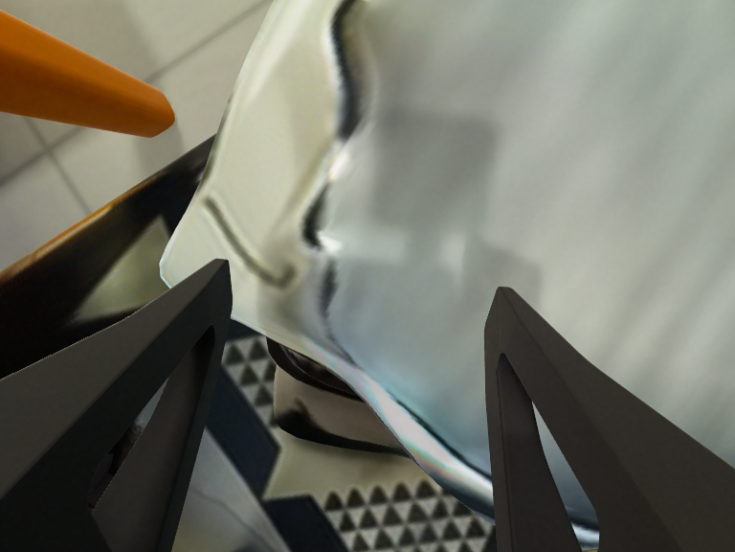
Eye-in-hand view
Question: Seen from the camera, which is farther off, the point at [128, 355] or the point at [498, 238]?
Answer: point at [498, 238]

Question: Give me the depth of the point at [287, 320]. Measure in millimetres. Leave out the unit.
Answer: 223

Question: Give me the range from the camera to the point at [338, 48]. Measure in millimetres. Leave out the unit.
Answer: 213

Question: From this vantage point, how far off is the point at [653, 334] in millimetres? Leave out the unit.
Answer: 238

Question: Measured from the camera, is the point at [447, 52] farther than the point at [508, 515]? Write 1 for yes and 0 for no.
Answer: 1

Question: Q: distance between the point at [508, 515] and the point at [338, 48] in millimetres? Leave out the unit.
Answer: 176

